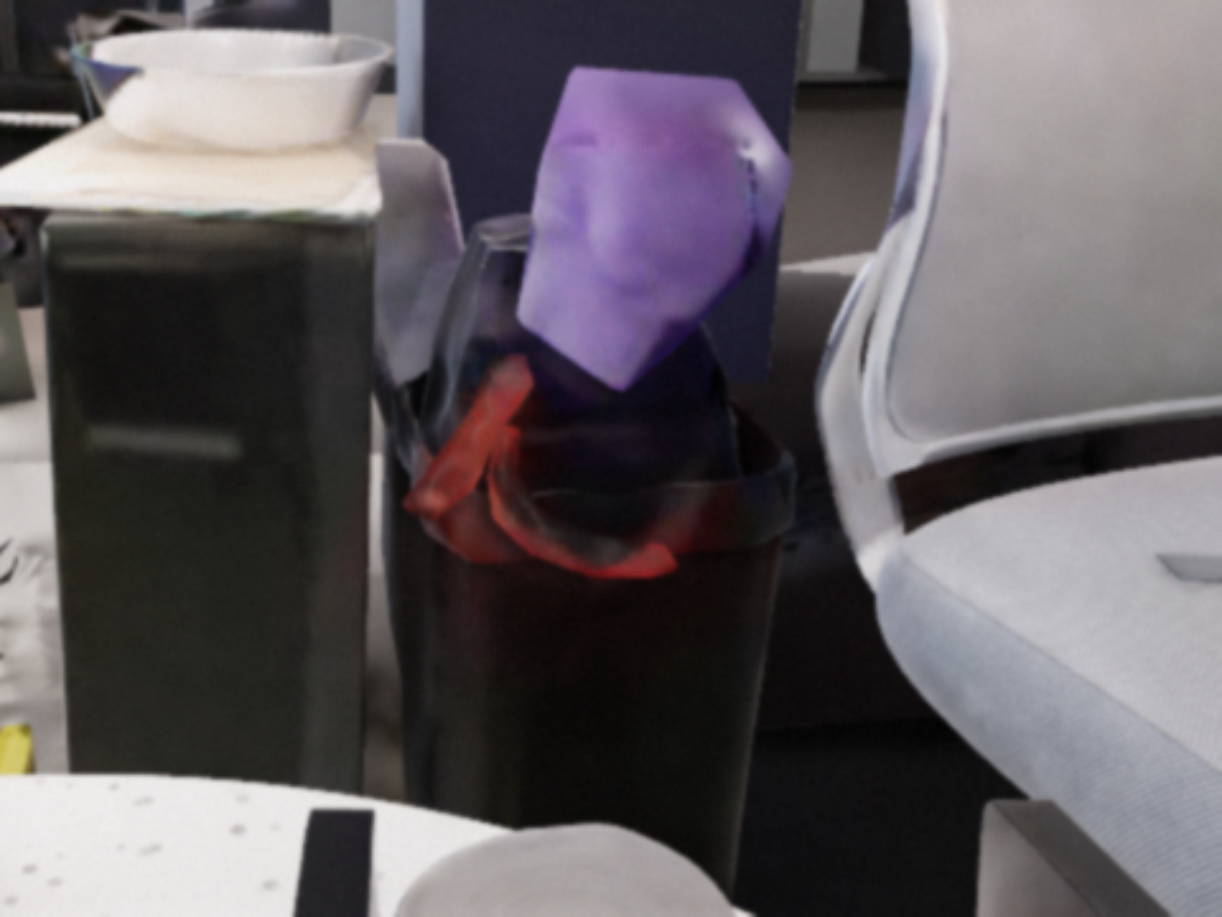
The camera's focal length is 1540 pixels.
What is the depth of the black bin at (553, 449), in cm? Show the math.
Actual size ≈ 22.6 cm
Opposite edges: (402, 467), (794, 495)
Size in pixels = √((794 − 402)² + (495 − 467)²) = 393 px
Distance = focal length × actual size / size in pixels = 1540 × 22.6 / 393 = 88.6 cm
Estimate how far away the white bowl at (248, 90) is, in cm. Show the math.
Actual size ≈ 19.2 cm
Opposite edges: (91, 87), (376, 87)
Size in pixels = 376 − 91 = 285 px
Distance = focal length × actual size / size in pixels = 1540 × 19.2 / 285 = 103.7 cm
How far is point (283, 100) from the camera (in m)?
1.007
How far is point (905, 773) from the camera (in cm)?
132.3
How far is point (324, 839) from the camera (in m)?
0.149
